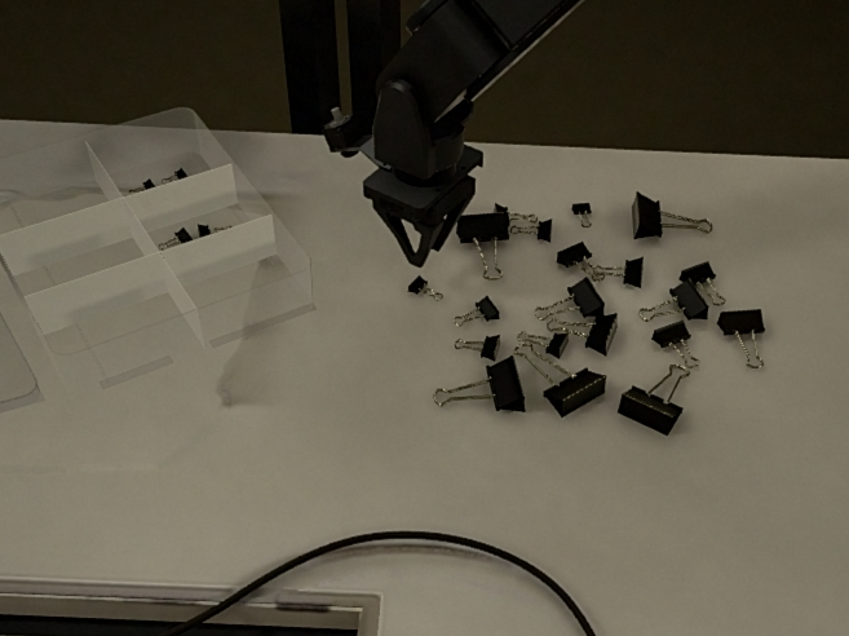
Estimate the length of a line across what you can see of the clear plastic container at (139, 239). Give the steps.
Real size ≈ 25.4 cm
Edges: (13, 287), (260, 194)
Apparent size = sqrt((260 - 13)^2 + (287 - 194)^2) = 264 px
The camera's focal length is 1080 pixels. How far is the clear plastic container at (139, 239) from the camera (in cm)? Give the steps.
Depth = focal length * real size / apparent size = 1080 * 25.4 / 264 = 103.9 cm
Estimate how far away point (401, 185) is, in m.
0.93
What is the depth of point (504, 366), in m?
0.96
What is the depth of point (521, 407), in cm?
95.2
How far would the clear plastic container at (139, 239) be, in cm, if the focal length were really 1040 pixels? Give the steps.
Depth = focal length * real size / apparent size = 1040 * 25.4 / 264 = 100.1 cm
